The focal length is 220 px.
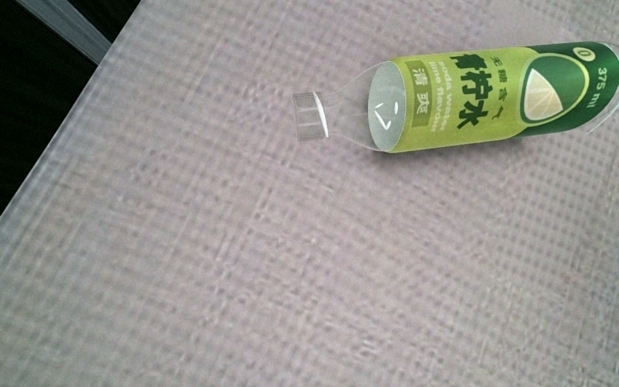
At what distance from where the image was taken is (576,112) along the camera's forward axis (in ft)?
0.455

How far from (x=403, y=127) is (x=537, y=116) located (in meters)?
0.086

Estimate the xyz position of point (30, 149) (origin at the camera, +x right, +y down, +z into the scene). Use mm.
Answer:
(-518, -81, 413)

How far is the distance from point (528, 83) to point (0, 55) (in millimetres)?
626

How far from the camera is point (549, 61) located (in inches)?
5.05

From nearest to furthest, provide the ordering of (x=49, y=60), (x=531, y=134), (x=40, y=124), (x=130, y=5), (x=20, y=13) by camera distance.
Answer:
(x=531, y=134) < (x=20, y=13) < (x=49, y=60) < (x=40, y=124) < (x=130, y=5)

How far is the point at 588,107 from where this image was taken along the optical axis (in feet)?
0.452

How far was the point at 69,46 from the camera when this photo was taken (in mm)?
393

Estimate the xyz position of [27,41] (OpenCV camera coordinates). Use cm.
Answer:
(-43.6, -23.5, 34.4)

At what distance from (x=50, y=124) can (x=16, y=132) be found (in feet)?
0.162

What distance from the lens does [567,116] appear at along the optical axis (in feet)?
0.460

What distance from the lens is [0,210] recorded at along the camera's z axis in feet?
1.365

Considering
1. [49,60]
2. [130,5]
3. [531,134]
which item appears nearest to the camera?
[531,134]

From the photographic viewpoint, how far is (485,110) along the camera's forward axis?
0.128 metres

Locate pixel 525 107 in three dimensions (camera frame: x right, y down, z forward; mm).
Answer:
(127, -50, 131)

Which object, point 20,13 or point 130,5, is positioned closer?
point 20,13

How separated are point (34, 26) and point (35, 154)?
22.3 cm

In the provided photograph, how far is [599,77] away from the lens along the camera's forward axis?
0.130 metres

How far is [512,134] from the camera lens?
148mm

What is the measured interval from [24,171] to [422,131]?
67.1 centimetres

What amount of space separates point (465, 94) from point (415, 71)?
31mm

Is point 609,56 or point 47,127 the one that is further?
point 47,127
